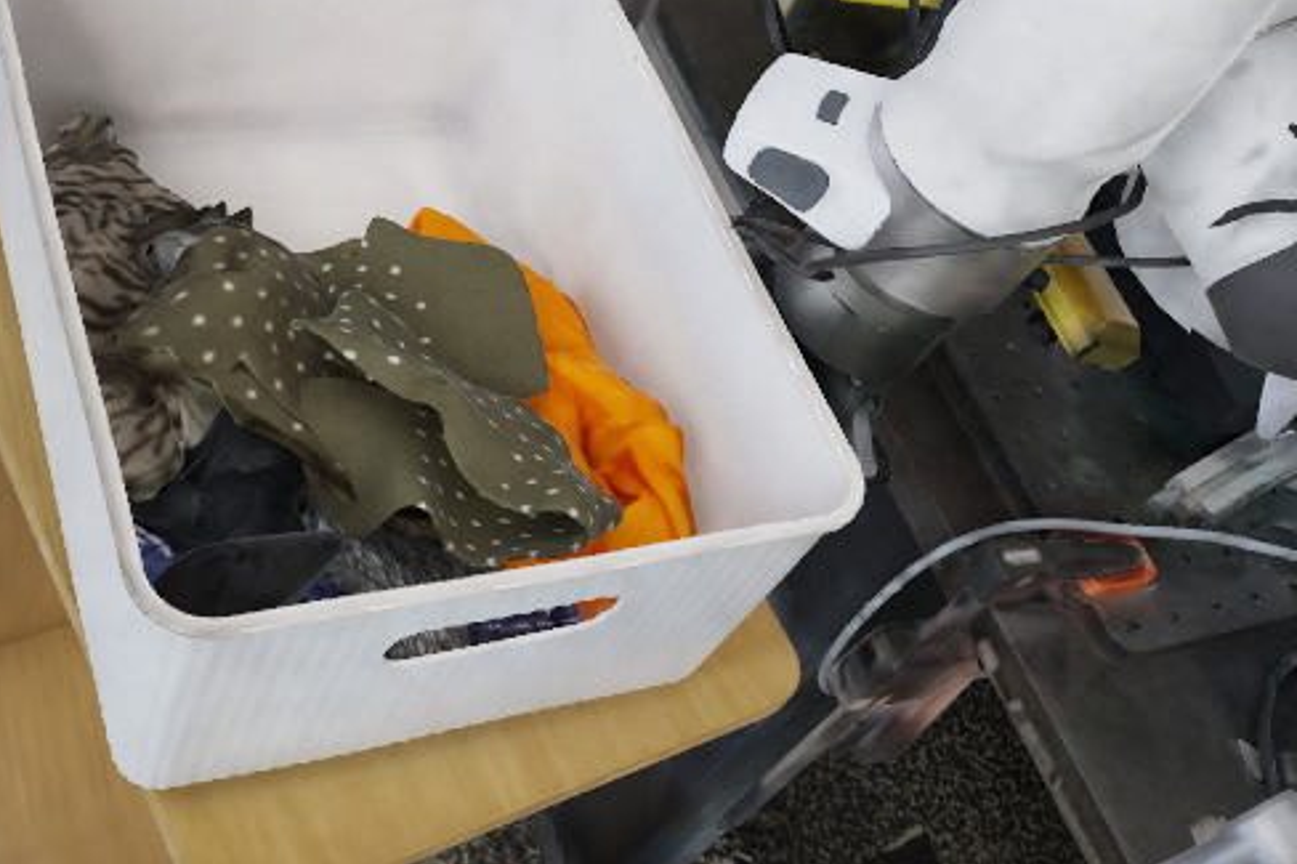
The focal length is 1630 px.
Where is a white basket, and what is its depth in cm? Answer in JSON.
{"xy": [304, 89], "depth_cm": 88.5}
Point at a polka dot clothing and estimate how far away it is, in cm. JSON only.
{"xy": [485, 477], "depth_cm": 65.1}
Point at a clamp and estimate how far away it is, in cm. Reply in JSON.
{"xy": [904, 657], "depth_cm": 75.8}
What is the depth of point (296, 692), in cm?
60.3
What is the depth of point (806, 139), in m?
0.635
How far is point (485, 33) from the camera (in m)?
0.885
